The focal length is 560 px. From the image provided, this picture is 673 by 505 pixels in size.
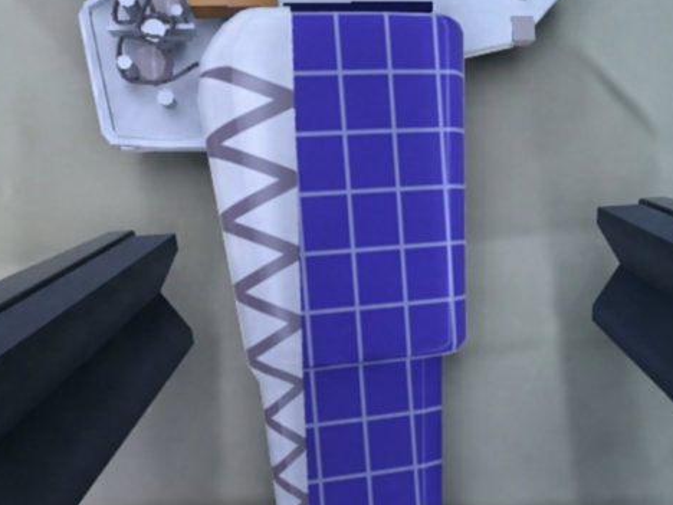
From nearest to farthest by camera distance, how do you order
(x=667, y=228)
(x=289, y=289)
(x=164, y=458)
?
(x=667, y=228) → (x=289, y=289) → (x=164, y=458)

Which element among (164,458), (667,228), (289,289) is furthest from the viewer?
(164,458)

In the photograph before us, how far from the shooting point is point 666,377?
0.074 meters

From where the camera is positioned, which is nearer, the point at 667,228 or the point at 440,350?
the point at 667,228

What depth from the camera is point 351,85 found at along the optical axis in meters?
0.106

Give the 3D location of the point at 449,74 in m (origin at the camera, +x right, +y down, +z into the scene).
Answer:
(0.022, -0.034, 0.109)

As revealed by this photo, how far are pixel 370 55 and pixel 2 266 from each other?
9.8 cm

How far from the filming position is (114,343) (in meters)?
0.084

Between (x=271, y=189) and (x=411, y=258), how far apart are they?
0.030 m

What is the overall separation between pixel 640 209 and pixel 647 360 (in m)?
0.026

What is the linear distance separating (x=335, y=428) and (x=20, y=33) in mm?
122

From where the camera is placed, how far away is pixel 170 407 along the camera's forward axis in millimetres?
128

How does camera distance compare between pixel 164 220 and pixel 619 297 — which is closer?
pixel 619 297

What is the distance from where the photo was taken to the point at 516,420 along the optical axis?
12.1 centimetres

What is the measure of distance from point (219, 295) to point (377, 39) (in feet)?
0.214

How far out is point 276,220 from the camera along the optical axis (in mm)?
104

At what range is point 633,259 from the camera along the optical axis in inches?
3.43

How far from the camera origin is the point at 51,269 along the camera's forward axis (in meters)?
0.079

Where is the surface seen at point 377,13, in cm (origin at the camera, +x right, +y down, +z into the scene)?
(0.8, -4.5, 10.6)

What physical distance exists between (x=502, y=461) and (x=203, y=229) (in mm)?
85

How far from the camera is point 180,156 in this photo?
0.448 feet

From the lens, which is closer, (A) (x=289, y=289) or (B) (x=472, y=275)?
(A) (x=289, y=289)

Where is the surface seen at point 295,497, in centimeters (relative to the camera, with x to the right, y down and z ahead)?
(-0.8, 4.7, 10.8)
